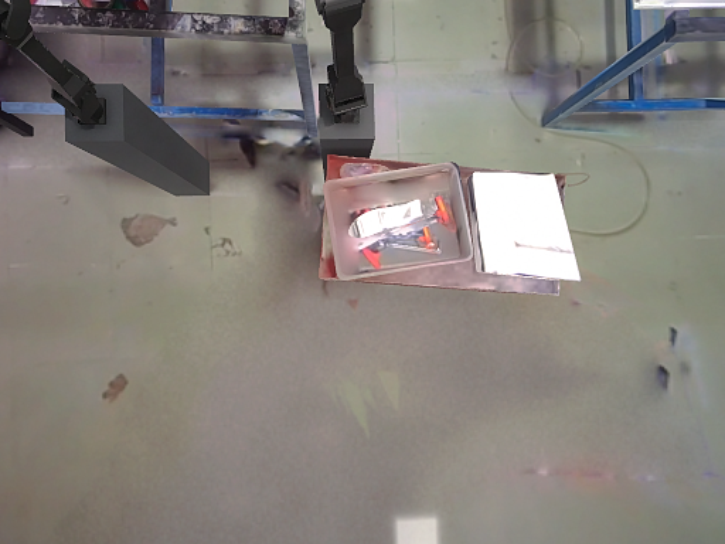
(1) farther from camera: the translucent plastic tub at (x=452, y=244) than the point at (x=343, y=24)? (Y/N)
Solution: Y
(2) Is the point at (x=332, y=6) farther from the camera than the white cardboard box at (x=514, y=235), or is it the other way around?
Solution: Of the two, the point at (x=332, y=6) and the white cardboard box at (x=514, y=235), the farther is the white cardboard box at (x=514, y=235).
(3) Compute the norm of the vector from the white cardboard box at (x=514, y=235) to the point at (x=343, y=24). Roughly is fine.
Solution: The point at (x=343, y=24) lies at a distance from the white cardboard box at (x=514, y=235) of about 0.7 m.
(4) What's the camera's distance to the point at (x=20, y=41)? Roughly is fine.
Solution: From where the picture was taken, the point at (x=20, y=41) is about 0.8 m away.
